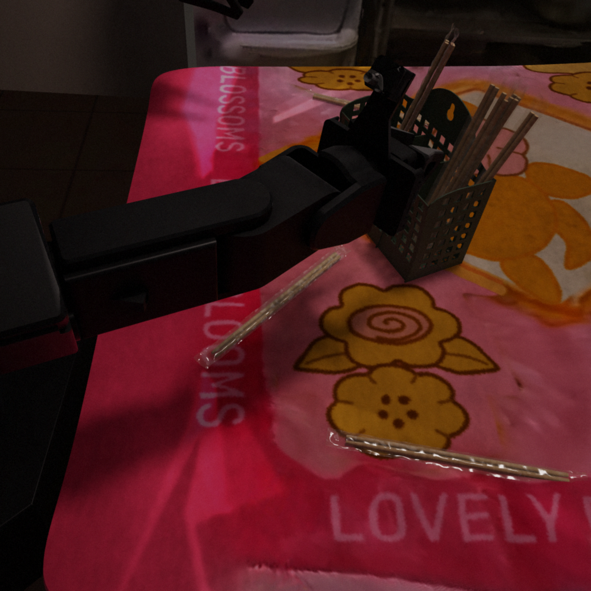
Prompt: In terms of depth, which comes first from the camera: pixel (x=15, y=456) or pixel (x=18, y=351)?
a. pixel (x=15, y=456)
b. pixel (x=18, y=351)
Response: b. pixel (x=18, y=351)

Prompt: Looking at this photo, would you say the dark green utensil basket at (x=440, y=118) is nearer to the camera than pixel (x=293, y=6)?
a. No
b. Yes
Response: b. Yes

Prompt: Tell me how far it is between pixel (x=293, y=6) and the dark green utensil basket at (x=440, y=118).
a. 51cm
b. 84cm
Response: b. 84cm

